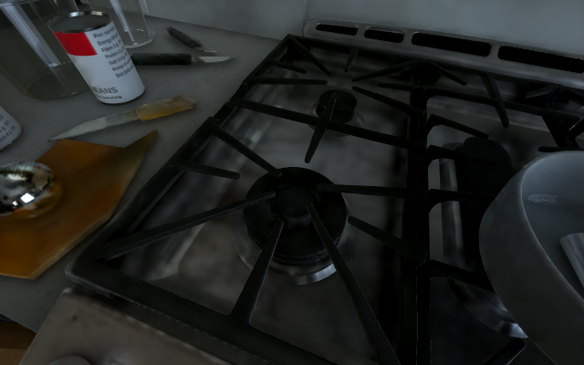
Q1. The shiny rounded metal kitchenware at column 42, row 192 — depth?
A1. 23.4 centimeters

Q2. So which is further, the can at column 87, row 48 or the black-handled kitchen knife at column 151, row 57?
A2. The black-handled kitchen knife

Q3. Quick one: the burner cap at column 287, row 198 or the spot at pixel column 502, row 241, which is farther out from the camera?
A3. The burner cap at column 287, row 198

Q4. How much distance separates the camera from the orange cutting board at column 39, row 243?
A4. 23.1 centimeters

Q5. Estimate the camera's range to the spot at pixel column 569, row 112.
A5. 42.1 centimeters

